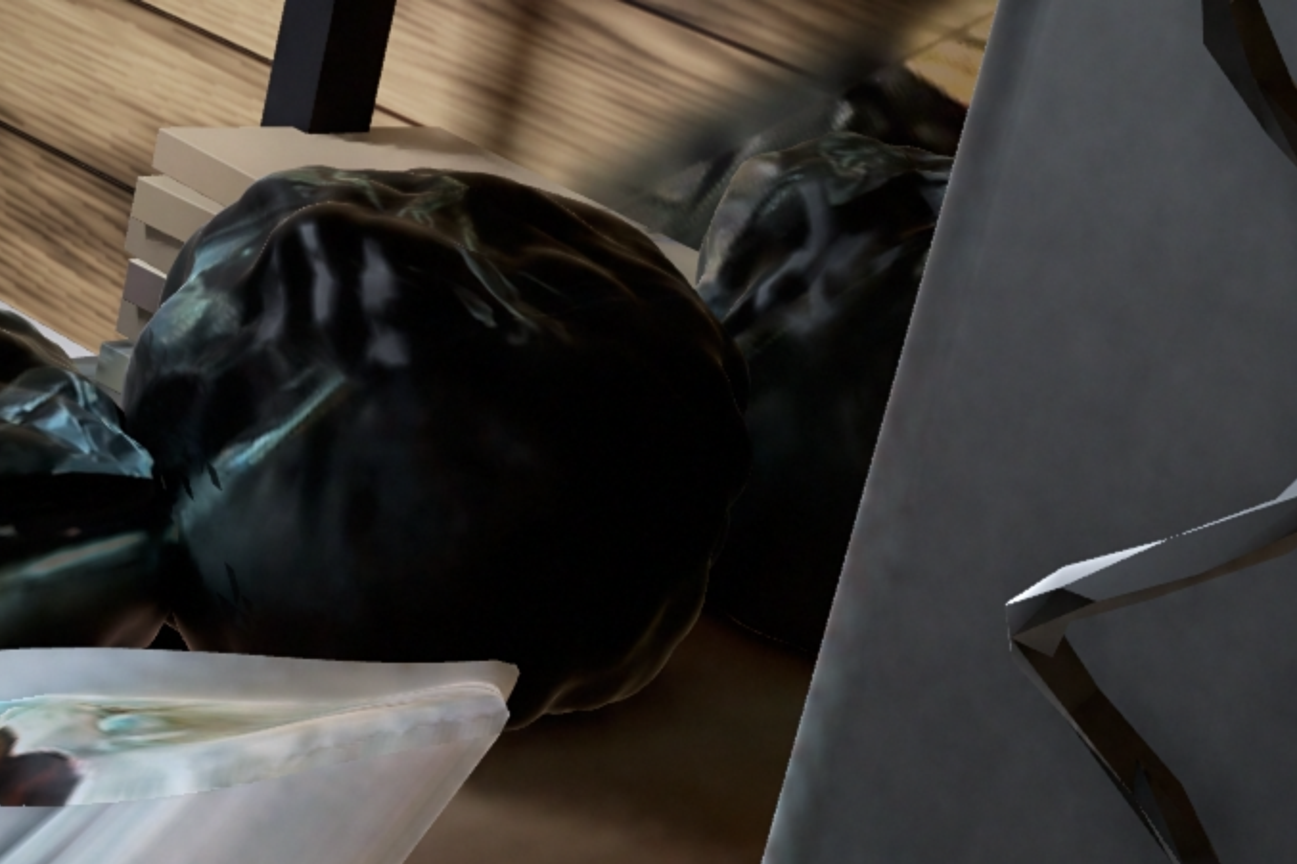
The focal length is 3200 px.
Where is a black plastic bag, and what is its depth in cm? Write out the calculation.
Position in the image: (386, 433)
Edge pixels: (130, 358), (729, 511)
Span in pixels = sqrt((729 - 130)^2 + (511 - 358)^2) = 618 px
True span ≈ 30.7 cm
Depth = focal length * true span / span in pixels = 3200 * 30.7 / 618 = 159.0 cm
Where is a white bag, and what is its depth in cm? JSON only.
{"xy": [184, 851], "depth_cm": 107.9}
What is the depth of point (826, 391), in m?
1.731
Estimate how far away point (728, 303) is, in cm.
179.3
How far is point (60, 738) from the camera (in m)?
1.111
